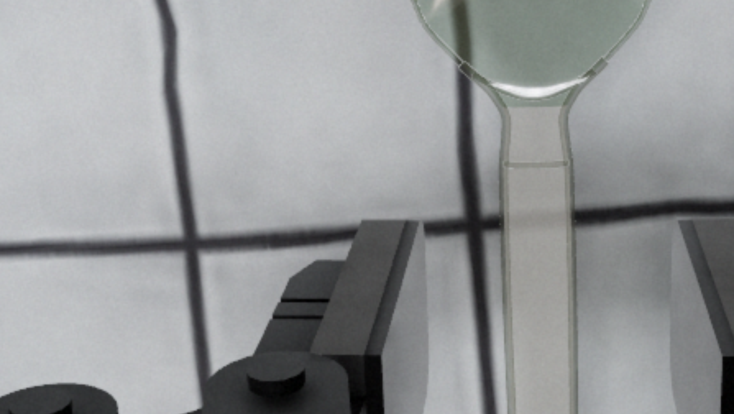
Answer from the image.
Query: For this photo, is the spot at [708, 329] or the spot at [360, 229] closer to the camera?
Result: The spot at [708, 329]
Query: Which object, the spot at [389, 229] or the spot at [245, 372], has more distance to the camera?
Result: The spot at [389, 229]
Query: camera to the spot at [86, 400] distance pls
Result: Around 11.5 centimeters
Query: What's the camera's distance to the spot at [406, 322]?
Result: Around 14.0 centimeters
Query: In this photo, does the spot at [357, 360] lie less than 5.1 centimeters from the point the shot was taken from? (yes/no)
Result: No
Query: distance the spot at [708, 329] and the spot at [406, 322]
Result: Around 3.1 centimeters
